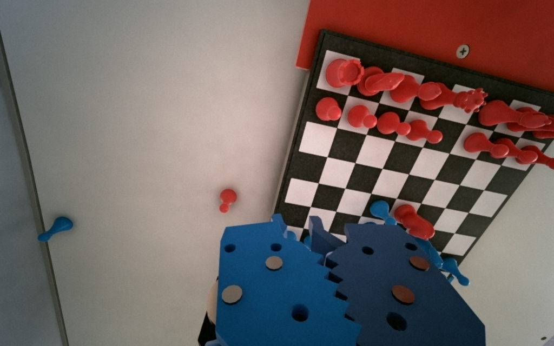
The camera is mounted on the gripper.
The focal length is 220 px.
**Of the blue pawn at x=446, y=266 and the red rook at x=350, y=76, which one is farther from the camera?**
the blue pawn

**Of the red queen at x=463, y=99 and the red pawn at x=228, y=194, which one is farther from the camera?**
the red pawn

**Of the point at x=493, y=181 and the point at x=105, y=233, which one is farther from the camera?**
the point at x=105, y=233

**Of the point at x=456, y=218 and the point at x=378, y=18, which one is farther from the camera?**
the point at x=456, y=218

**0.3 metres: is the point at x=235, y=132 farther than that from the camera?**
no

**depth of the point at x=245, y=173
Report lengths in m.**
approximately 0.181 metres

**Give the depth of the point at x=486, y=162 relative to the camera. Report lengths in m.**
approximately 0.161 metres

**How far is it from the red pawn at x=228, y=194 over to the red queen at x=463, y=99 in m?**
approximately 0.164 metres

